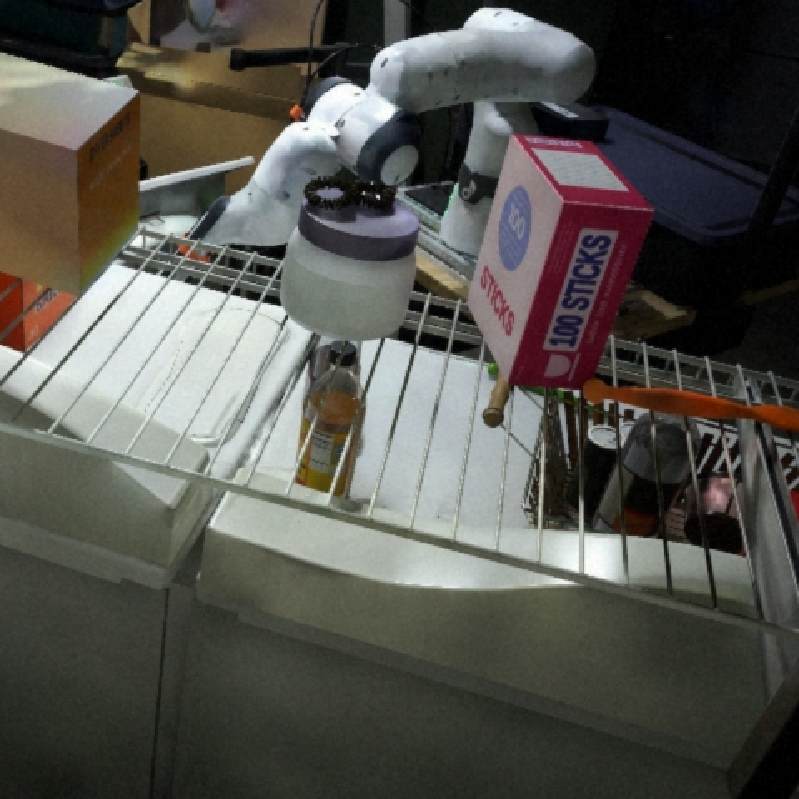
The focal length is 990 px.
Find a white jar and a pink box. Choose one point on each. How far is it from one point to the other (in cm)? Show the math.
White jar: at (370, 295), depth ≈ 71.1 cm
Pink box: at (540, 302), depth ≈ 67.9 cm
Offset across the image ≈ 11.4 cm
Depth offset = 71.1 − 67.9 = 3.2 cm
Total distance = √(offset across the image² + depth offset²) = √(11.4² + 3.2²) = 11.8 cm
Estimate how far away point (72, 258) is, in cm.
71.9
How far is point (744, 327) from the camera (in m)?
1.948
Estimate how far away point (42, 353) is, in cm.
122.7
